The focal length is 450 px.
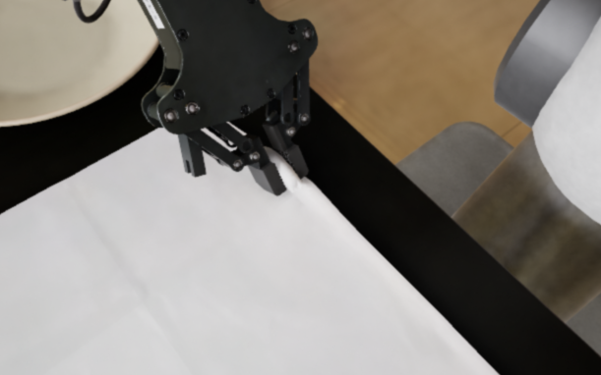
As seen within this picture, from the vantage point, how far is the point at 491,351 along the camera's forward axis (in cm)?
22.0

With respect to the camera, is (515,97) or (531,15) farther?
(515,97)

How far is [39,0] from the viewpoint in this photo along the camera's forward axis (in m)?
0.337

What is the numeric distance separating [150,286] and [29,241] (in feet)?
0.246

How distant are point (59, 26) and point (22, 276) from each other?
0.189 m

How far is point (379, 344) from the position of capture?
21.1 centimetres

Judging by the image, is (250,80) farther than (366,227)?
No

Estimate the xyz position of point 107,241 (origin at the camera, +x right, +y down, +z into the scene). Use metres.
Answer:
(-0.100, 0.028, 0.235)

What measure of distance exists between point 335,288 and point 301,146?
96 mm

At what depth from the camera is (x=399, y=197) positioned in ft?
0.865

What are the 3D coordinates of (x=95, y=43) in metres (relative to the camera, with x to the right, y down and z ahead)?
(-0.142, -0.100, 0.315)

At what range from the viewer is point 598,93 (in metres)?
0.176

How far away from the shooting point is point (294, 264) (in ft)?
0.747

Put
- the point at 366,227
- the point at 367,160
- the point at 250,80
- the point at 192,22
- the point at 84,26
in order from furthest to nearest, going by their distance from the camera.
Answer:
the point at 84,26 → the point at 367,160 → the point at 366,227 → the point at 250,80 → the point at 192,22

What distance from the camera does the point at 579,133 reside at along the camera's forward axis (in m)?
0.188

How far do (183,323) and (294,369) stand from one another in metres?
0.055

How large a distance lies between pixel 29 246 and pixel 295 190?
142 mm

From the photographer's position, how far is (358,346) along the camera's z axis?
210 mm

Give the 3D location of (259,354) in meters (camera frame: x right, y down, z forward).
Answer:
(-0.019, 0.076, 0.205)

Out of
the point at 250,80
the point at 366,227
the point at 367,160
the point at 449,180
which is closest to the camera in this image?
the point at 250,80

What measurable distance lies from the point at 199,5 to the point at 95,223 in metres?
0.128

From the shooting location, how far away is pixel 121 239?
0.236 metres

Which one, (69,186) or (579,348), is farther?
(69,186)
